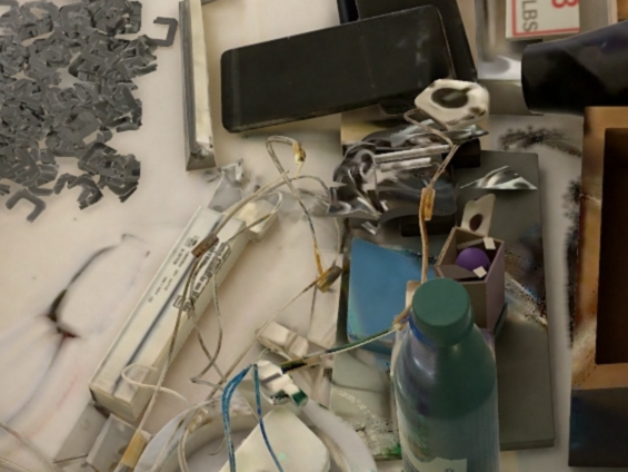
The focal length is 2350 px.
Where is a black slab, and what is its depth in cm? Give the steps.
Pixel: (400, 40)
Endpoints: (221, 95), (447, 44)
Apparent span = √((447 − 221)² + (95 − 44)²) = 232 px
Physical span ≈ 16.6 cm
Distance from the camera = focal length × physical span ÷ apparent span = 2350 × 16.6 ÷ 232 = 168.1 cm
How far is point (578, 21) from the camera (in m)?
1.607
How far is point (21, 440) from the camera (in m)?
1.512
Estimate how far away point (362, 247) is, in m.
1.551
